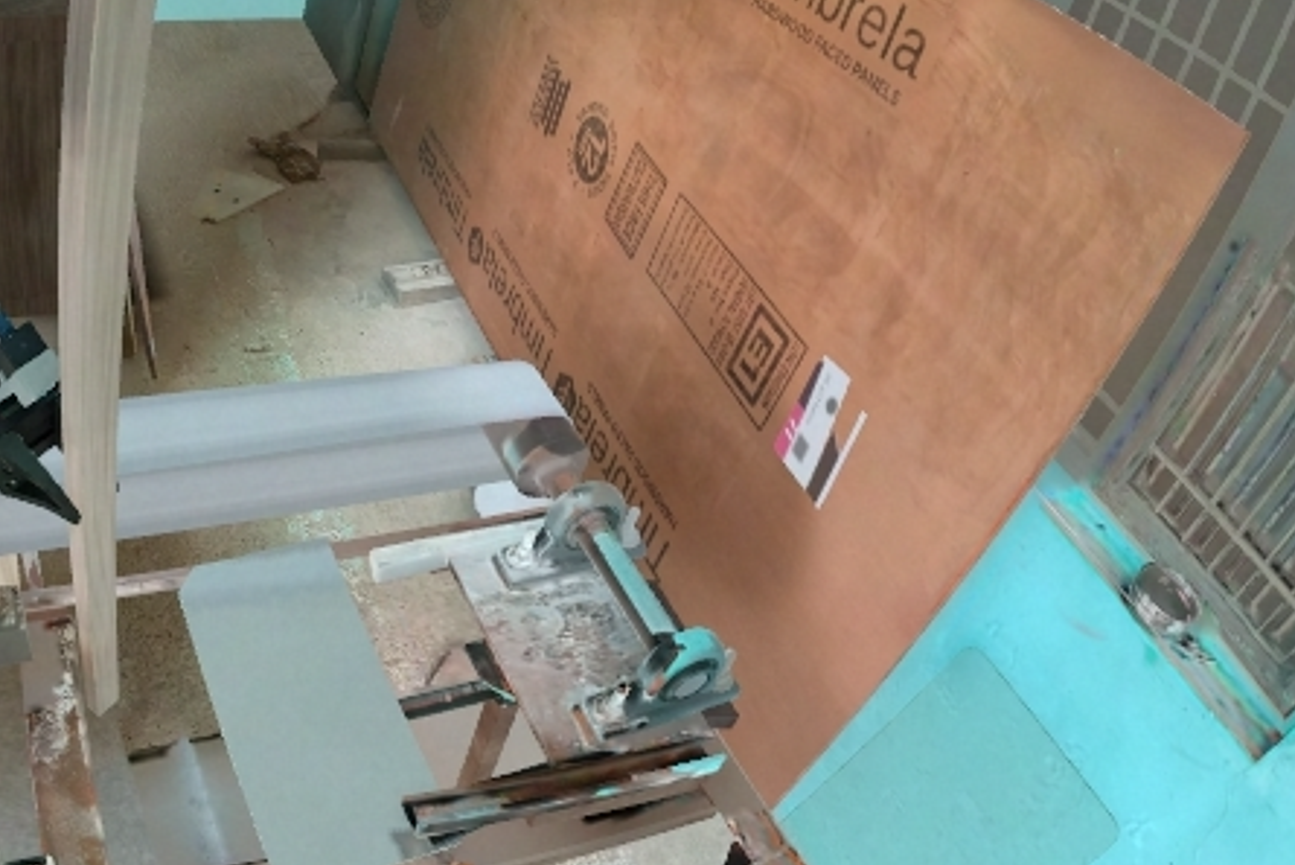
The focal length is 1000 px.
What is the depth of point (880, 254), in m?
1.35
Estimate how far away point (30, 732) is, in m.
0.82
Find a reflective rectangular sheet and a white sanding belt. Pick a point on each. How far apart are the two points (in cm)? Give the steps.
Reflective rectangular sheet: pixel (307, 720), depth ≈ 89.9 cm
White sanding belt: pixel (187, 444), depth ≈ 94.6 cm
Difference in the image plane ≈ 29.1 cm
Depth difference = 94.6 − 89.9 = 4.7 cm
Total distance = √(difference in the image plane² + depth difference²) = √(29.1² + 4.7²) = 29.5 cm
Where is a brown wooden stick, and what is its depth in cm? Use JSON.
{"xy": [97, 149], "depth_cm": 41.3}
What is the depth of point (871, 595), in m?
1.40
